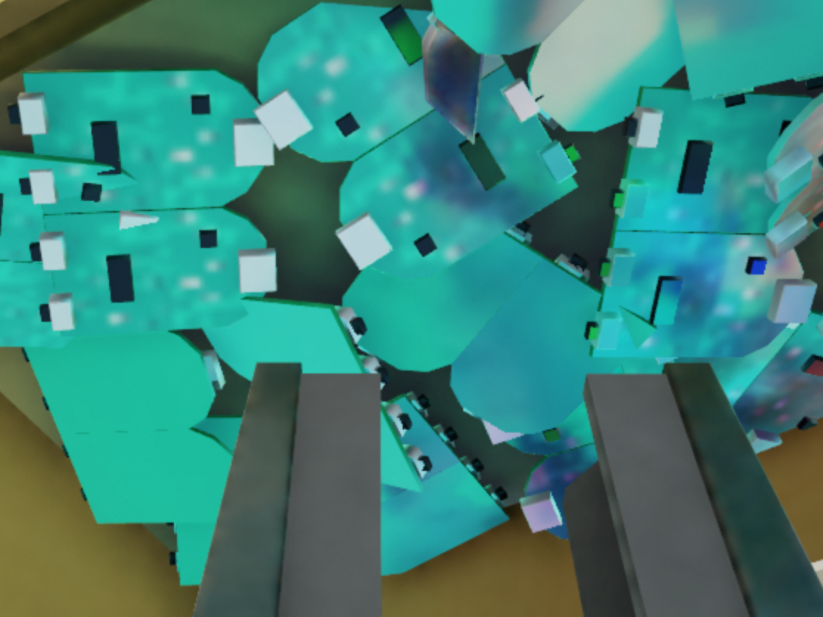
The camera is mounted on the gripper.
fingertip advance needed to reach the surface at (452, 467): 75 millimetres
